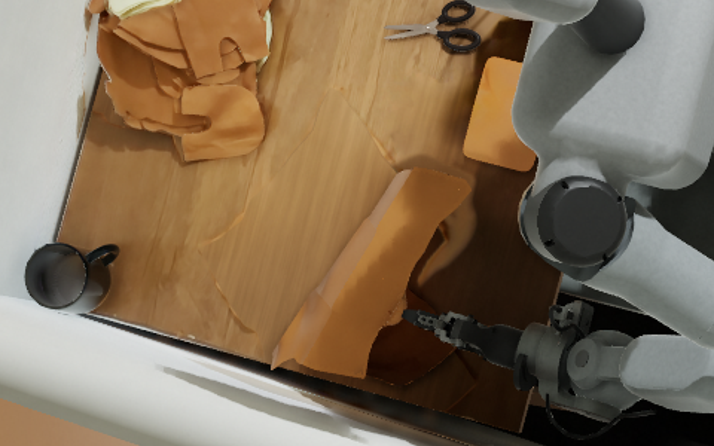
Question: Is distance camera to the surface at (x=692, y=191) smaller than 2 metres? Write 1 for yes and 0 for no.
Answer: 0

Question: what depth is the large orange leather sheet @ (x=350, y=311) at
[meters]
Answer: It's roughly 4.53 metres from the lens.

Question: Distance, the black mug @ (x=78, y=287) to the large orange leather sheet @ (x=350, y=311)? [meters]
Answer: Just about 0.40 metres.

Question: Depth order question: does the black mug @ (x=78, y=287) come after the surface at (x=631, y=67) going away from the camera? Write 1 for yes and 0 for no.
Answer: 1

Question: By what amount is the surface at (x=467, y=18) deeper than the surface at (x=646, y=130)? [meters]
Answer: 0.70 metres behind.

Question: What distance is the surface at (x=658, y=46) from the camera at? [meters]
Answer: Depth: 3.92 metres.

